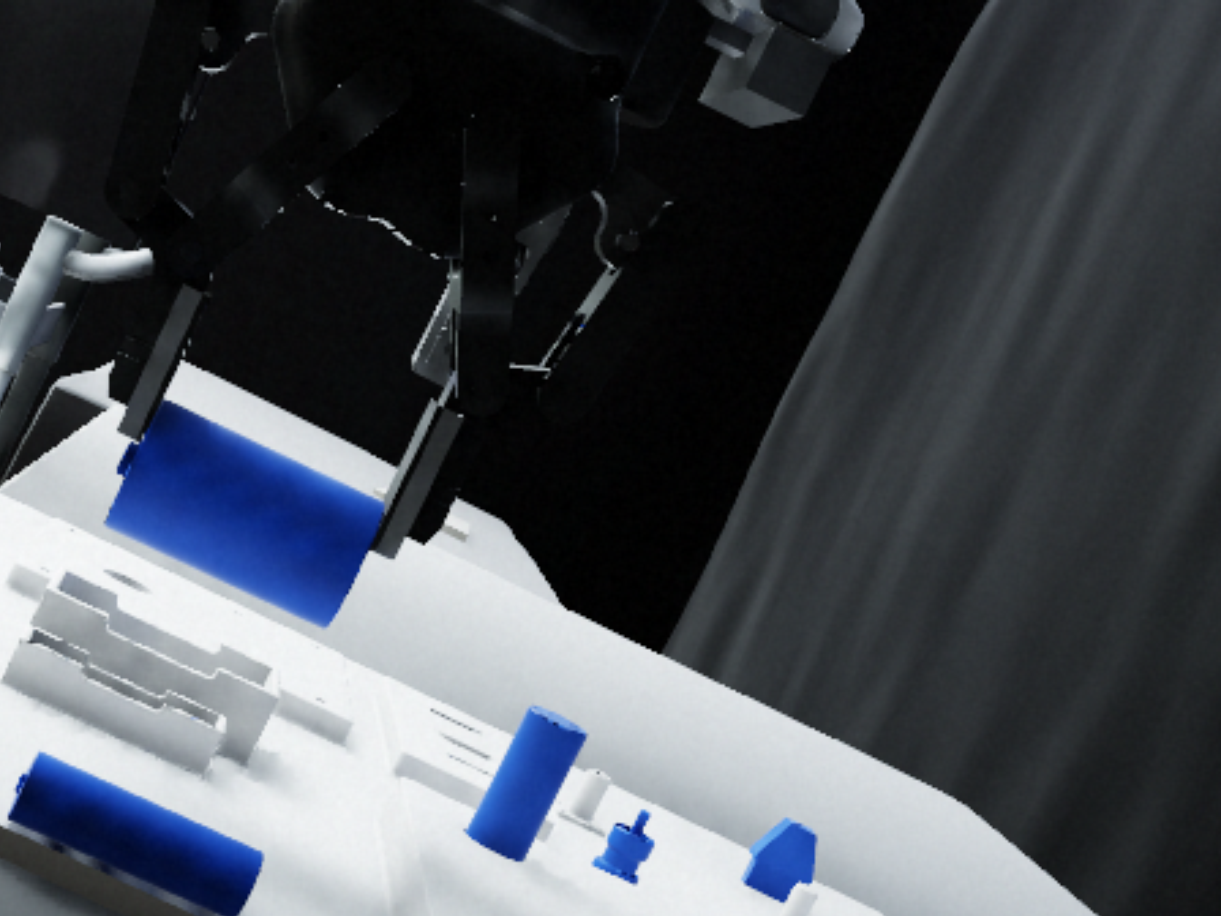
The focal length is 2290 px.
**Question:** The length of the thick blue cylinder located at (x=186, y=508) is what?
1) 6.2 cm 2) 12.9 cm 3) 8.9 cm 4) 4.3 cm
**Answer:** 1)

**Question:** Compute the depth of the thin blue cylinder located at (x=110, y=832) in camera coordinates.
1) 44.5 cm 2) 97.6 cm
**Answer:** 1)

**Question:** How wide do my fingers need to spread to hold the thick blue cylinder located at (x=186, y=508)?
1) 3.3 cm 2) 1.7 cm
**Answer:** 1)

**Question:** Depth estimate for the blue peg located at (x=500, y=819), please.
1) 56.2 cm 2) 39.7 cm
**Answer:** 1)

